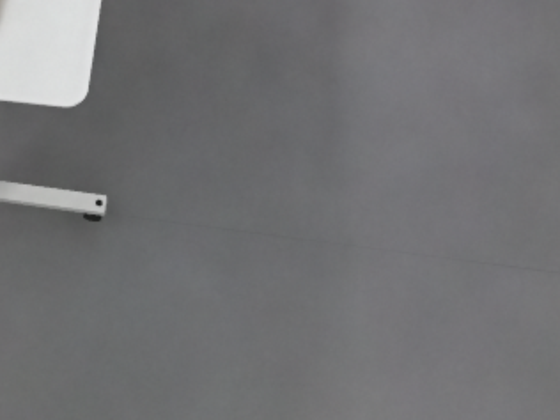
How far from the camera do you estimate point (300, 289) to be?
3279 millimetres

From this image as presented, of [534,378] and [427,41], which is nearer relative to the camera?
[534,378]

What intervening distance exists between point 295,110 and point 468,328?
0.65m

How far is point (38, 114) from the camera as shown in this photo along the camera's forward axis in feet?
11.07

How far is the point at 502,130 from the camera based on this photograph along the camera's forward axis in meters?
3.46

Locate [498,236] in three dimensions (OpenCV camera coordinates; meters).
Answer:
(0.503, 0.061, 3.366)

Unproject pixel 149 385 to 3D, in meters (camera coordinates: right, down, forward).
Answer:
(-0.287, 0.387, 3.172)

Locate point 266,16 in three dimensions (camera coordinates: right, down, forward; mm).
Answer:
(-33, -471, 3514)

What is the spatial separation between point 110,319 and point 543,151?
3.594 feet

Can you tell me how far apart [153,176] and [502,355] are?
0.89 meters

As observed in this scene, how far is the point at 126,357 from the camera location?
3.19 meters

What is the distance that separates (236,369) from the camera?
3202 millimetres

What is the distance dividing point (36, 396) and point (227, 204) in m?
0.62

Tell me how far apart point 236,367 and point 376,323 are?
13.11 inches

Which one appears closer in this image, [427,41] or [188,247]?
[188,247]

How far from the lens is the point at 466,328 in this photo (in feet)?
10.77

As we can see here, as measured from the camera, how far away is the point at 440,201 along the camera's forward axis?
3384mm

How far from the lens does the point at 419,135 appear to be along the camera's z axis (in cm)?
343.8

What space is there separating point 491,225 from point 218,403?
2.496 ft

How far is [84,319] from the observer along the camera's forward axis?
321.0 cm
